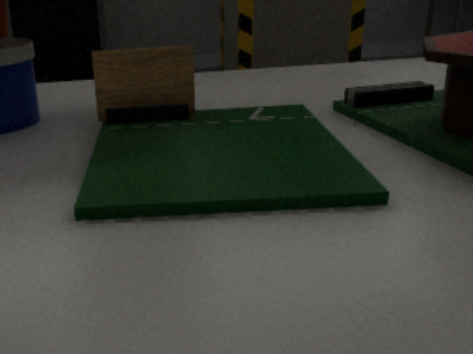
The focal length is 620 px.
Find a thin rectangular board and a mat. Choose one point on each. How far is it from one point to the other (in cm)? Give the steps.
Thin rectangular board: at (132, 86), depth: about 44.6 cm
Mat: at (400, 109), depth: about 43.5 cm
Gap across the image: about 19.1 cm
Depth gap = 44.6 - 43.5 = 1.1 cm
Distance = sqrt(gap across the image^2 + depth gap^2) = sqrt(19.1^2 + 1.1^2) = 19.1 cm
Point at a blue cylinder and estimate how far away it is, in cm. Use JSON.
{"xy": [4, 76], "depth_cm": 45.8}
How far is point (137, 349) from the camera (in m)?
0.202
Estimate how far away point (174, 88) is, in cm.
44.6
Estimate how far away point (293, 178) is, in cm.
32.0
